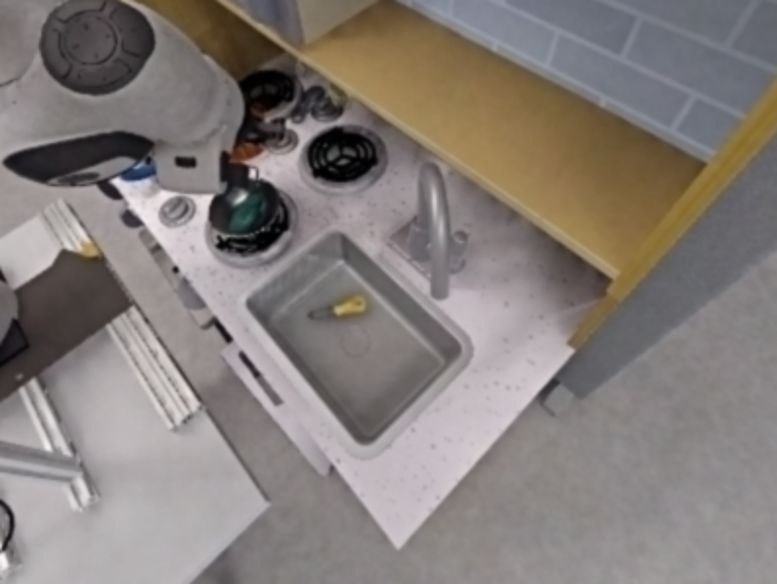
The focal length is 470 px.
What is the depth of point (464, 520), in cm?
96.0
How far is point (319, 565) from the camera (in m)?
0.94
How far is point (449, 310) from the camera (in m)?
0.57
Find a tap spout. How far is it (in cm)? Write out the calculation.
Position in the image: (431, 214)
Endpoints: (428, 161), (439, 299)
Apparent size = sqrt((439 - 428)^2 + (299 - 161)^2) = 138 px
True size: about 13.0 cm
Distance = focal length * true size / apparent size = 470 * 13.0 / 138 = 44.3 cm
